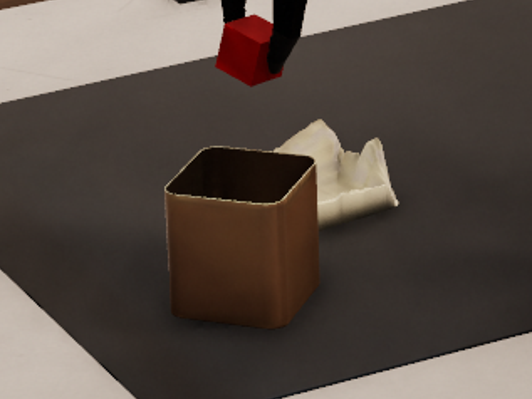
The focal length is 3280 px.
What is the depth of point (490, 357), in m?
1.889
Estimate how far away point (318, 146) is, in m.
2.115
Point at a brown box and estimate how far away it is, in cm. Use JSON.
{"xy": [262, 280], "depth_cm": 191.6}
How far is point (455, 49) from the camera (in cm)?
232.3
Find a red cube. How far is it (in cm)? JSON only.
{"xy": [240, 51], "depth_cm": 198.2}
